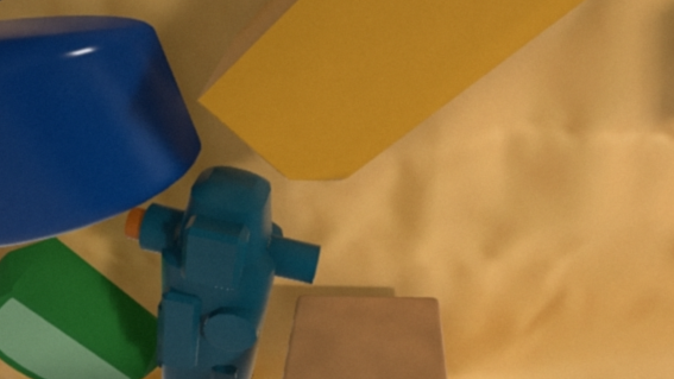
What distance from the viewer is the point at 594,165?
94 mm

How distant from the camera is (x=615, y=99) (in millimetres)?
87

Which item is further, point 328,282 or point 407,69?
point 328,282

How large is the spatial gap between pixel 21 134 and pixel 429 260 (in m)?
0.08

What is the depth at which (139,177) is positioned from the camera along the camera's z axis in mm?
88

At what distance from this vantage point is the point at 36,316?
4.13 inches

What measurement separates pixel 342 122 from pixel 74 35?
0.04 m

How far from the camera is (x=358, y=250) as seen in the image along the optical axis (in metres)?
0.11

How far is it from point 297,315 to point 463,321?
4.2 cm

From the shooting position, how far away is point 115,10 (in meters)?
0.09

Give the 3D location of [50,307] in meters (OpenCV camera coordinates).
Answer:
(-0.056, 0.024, 0.106)

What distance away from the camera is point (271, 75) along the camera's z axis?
0.206 ft

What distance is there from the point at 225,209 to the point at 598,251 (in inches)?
3.00

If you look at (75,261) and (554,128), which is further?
(75,261)

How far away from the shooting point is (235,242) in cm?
8.6

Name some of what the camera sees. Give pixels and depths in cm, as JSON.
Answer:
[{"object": "teal toy", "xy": [202, 295], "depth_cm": 9.4}, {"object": "green arch brick", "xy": [46, 338], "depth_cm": 10.8}]

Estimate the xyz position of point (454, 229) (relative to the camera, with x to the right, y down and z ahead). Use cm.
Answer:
(2.5, 0.9, 10.5)

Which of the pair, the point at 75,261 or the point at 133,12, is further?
the point at 75,261
